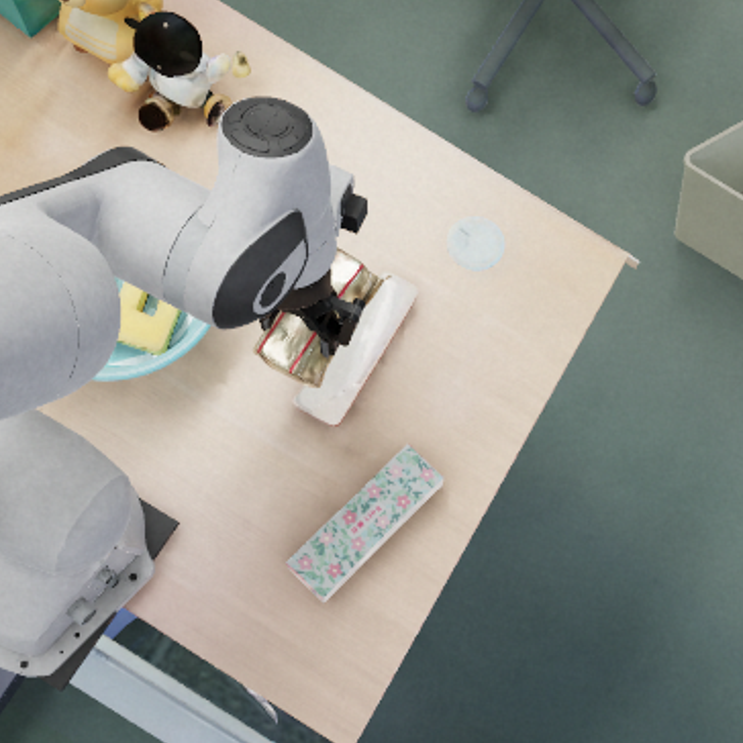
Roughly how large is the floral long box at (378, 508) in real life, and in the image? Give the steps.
Real span ≈ 18.0 cm
Edge pixels: (304, 583), (426, 461)
Apparent span = sqrt((426 - 304)^2 + (583 - 461)^2) = 173 px
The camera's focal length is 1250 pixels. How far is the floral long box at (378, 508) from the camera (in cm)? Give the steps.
Distance from the camera = focal length * real span / apparent span = 1250 * 18.0 / 173 = 130.1 cm
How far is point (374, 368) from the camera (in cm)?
140.0
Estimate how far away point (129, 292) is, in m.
1.36
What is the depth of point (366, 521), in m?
1.32
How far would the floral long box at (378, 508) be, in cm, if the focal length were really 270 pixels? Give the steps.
Distance from the camera = focal length * real span / apparent span = 270 * 18.0 / 173 = 28.1 cm
